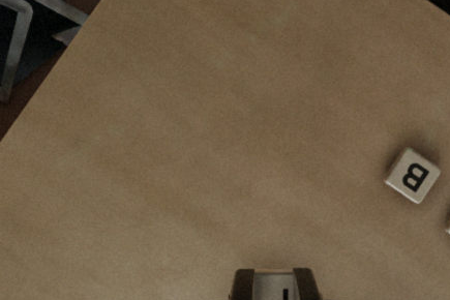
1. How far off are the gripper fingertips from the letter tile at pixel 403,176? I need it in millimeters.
77
